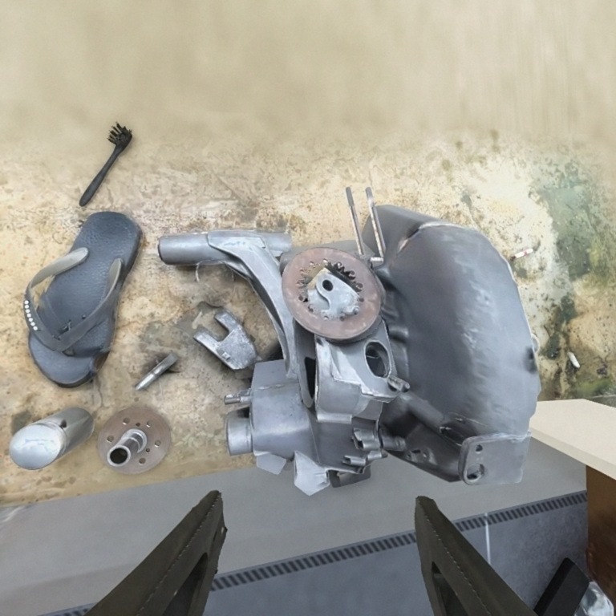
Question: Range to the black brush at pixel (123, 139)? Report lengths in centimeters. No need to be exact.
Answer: 38 cm

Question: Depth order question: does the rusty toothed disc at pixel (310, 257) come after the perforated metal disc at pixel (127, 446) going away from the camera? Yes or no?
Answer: no

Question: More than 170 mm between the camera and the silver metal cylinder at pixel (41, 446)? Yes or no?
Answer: yes

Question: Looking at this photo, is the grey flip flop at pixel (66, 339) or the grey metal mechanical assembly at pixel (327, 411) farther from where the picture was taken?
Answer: the grey flip flop

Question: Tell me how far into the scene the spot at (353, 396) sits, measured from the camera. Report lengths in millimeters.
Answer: 209 mm

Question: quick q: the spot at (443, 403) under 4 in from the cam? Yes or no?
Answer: no

